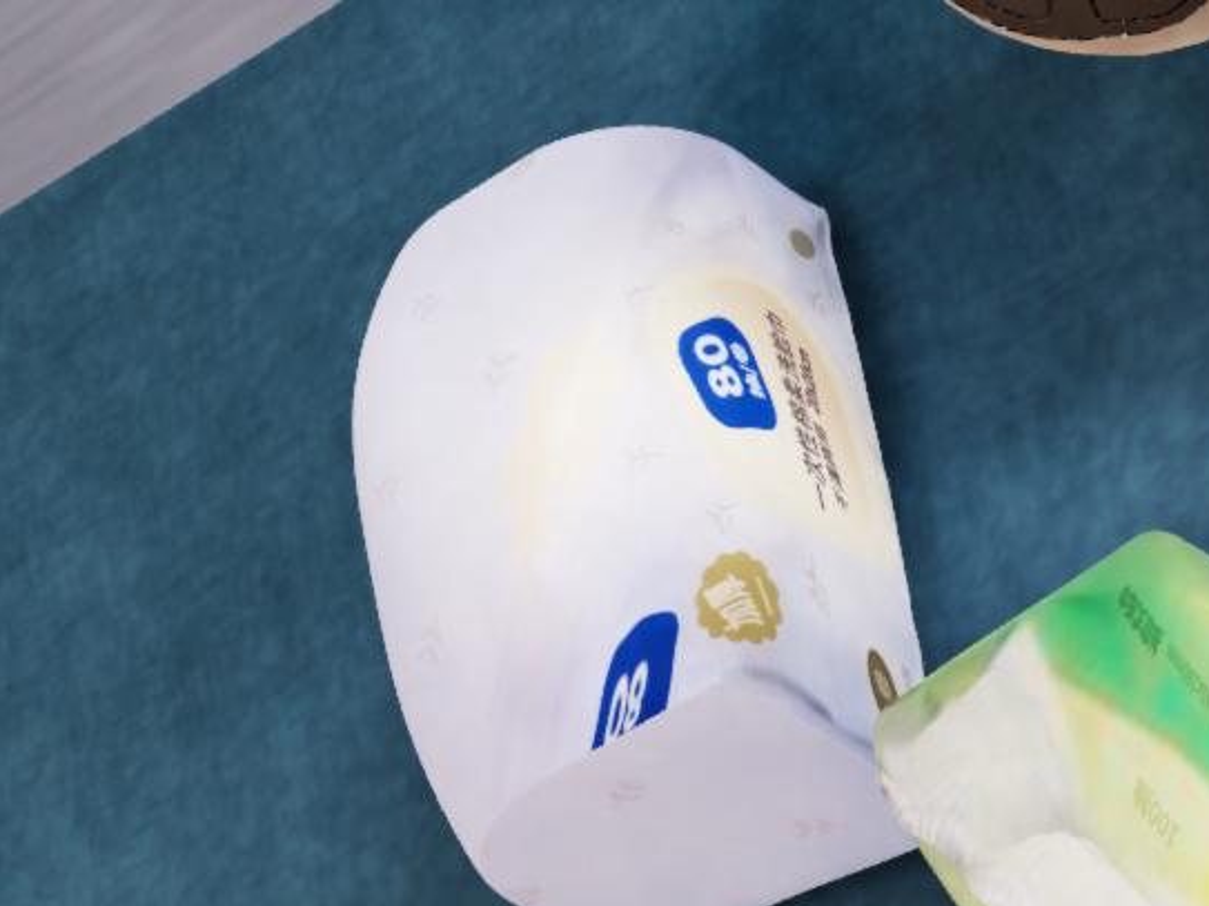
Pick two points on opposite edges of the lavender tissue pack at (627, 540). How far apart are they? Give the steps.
Real size ≈ 14.1 cm
Edges: (376, 597), (888, 481)
Apparent size = √((888 - 376)² + (597 - 481)²) = 525 px
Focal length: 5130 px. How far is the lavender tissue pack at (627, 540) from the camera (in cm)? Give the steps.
Distance from the camera = focal length · real size / apparent size = 5130 · 14.1 / 525 = 137.8 cm
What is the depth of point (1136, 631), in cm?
123.5
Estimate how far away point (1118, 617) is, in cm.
124.0
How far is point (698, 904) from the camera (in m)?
1.34
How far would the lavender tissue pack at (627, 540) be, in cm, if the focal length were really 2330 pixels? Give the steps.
Distance from the camera = focal length · real size / apparent size = 2330 · 14.1 / 525 = 62.6 cm
